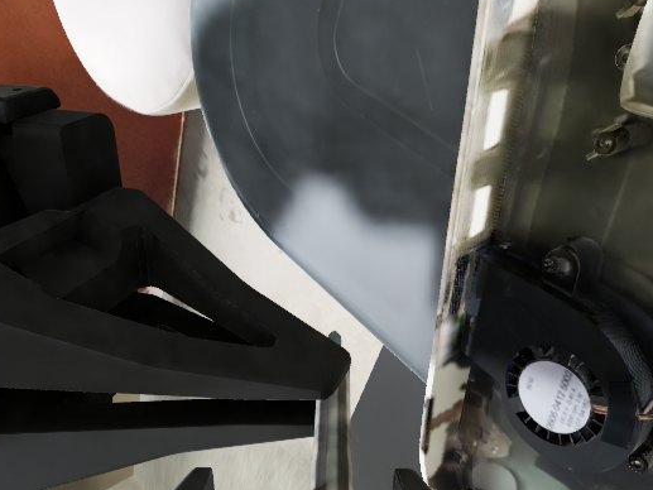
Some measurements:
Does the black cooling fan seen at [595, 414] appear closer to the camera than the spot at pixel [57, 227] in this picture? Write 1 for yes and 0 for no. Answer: 0
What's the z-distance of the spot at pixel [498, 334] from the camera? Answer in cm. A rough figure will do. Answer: It's 19 cm away.
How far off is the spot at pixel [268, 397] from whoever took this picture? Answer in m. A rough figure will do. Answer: Estimated at 0.13 m.
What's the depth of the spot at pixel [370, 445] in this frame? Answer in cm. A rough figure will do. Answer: 107 cm or so.
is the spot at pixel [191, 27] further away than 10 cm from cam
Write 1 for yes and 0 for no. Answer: 1
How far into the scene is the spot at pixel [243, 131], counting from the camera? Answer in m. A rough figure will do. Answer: 0.27 m or so.
